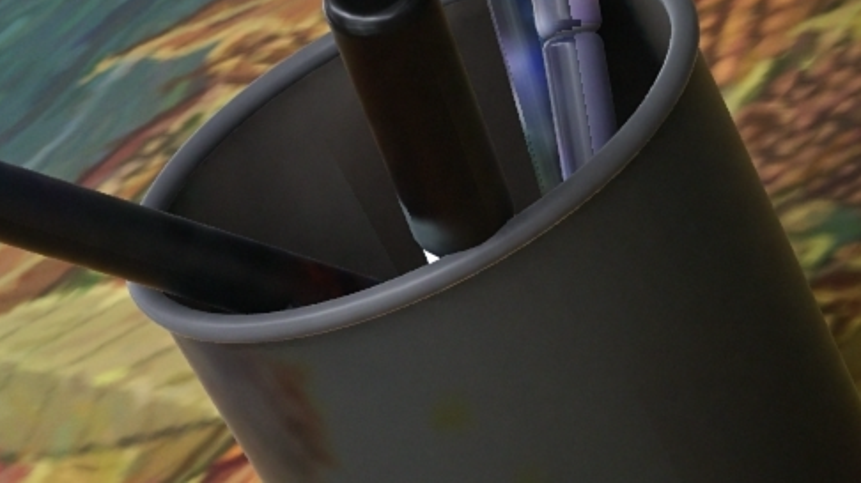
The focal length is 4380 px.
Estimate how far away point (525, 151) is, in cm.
62.9
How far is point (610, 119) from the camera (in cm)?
59.3
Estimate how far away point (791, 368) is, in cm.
58.0
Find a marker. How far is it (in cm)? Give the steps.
Pixel: (445, 114)
Edge pixels: (366, 118), (469, 80)
Apparent span = sqrt((469 - 366)^2 + (118 - 80)^2) = 110 px
Actual span ≈ 1.3 cm
Depth = focal length * actual span / apparent span = 4380 * 1.3 / 110 = 51.8 cm
